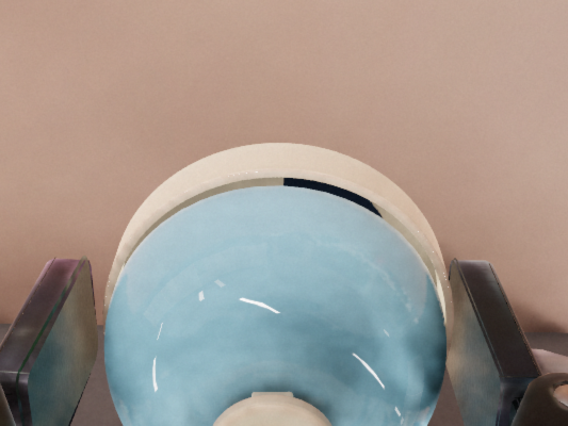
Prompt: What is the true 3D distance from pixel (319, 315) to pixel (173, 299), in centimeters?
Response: 2.2 cm

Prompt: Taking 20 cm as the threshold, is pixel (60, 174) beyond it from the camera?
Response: Yes

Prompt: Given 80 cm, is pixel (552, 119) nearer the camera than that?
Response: Yes

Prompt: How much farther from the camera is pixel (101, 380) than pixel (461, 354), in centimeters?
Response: 18.4 cm

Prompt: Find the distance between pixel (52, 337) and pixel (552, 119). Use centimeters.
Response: 25.1 cm

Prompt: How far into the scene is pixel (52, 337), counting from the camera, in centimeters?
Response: 12.2 cm

